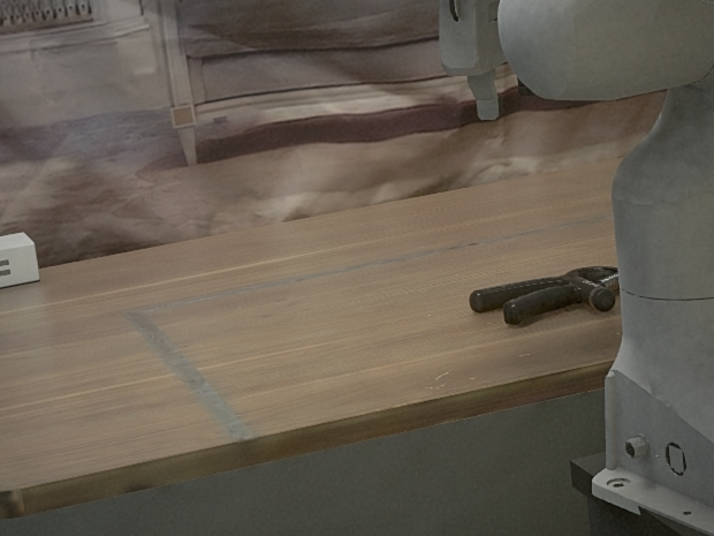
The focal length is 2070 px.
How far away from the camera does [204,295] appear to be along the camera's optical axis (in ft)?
7.089

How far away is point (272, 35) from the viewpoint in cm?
241.2

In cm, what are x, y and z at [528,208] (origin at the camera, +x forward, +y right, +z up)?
(237.6, 19.6, 6.9)

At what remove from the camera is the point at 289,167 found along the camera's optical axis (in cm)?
245.3

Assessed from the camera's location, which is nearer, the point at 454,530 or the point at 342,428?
the point at 342,428

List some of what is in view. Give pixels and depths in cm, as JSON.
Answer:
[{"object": "black grip strengthener", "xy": [592, 293], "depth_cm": 193.1}]

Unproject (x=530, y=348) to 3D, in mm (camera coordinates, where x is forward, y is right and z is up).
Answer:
(1849, 155, -72)

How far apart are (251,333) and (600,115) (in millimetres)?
721

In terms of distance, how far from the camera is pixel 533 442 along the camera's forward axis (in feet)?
11.735

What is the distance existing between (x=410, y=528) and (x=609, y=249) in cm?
144.6

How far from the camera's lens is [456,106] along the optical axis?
2.467 meters

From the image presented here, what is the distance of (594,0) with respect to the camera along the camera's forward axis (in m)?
1.317

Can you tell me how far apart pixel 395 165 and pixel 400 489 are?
3.704 feet

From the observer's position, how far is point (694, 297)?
1.395 meters

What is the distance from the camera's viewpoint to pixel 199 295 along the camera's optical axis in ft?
7.096

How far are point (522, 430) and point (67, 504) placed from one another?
1974 millimetres

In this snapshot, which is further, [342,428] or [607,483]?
[342,428]

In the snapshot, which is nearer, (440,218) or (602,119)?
(440,218)
